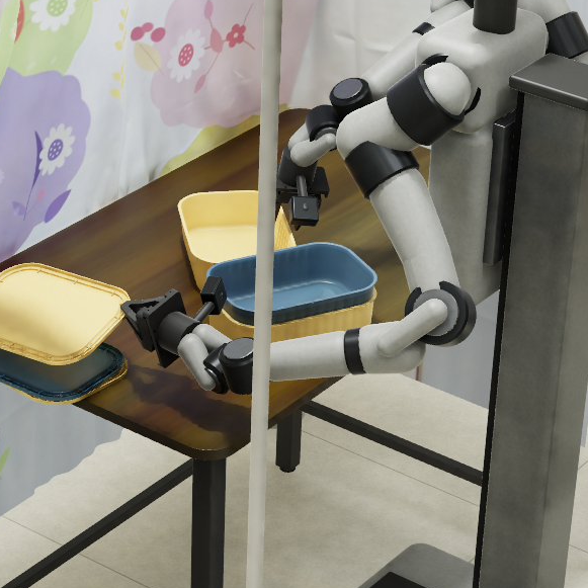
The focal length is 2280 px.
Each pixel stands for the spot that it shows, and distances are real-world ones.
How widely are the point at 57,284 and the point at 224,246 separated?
394 millimetres

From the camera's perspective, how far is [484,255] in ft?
10.657

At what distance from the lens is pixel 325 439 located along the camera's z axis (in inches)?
179.72

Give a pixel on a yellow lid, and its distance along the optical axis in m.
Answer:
(6, 314), 3.351 m

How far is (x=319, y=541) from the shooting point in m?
4.257

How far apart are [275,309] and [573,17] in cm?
60.1

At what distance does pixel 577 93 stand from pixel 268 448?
5.355 ft

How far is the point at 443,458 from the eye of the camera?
420.9cm

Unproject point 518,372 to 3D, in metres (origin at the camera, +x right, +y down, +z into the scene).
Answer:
(0.326, 0.114, 3.304)

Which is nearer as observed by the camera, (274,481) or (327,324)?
(327,324)

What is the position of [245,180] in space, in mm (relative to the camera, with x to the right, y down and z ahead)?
(-83, -194, 3907)

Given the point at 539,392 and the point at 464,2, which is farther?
the point at 464,2

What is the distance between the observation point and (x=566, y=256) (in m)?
3.173

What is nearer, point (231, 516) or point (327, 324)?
point (327, 324)

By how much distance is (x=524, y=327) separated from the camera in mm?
3265

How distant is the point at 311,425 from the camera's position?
460.9 centimetres

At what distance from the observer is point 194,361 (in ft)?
10.463

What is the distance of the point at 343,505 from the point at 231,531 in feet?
0.768
